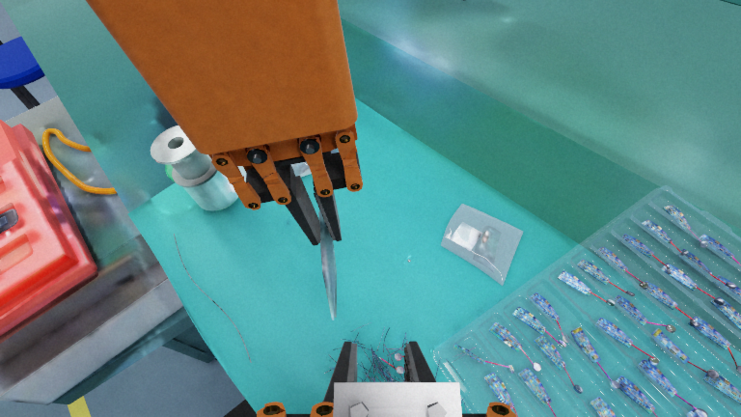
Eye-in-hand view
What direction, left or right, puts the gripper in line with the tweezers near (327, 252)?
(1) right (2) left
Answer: (2) left
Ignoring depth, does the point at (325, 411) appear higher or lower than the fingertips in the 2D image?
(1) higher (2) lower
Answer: (2) lower
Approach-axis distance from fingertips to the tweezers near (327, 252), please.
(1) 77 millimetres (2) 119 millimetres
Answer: (1) 77 millimetres
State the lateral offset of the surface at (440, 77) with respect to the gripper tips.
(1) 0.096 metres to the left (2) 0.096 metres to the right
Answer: (2) 0.096 metres to the right
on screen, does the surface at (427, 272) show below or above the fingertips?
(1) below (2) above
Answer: (2) above
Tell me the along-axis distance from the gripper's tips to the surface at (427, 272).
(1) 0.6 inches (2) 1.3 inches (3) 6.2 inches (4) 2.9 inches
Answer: (3) 6.2 inches
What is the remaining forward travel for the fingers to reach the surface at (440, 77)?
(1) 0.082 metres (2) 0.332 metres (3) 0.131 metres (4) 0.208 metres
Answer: (2) 0.332 metres
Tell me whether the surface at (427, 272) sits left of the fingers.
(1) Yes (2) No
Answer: (2) No
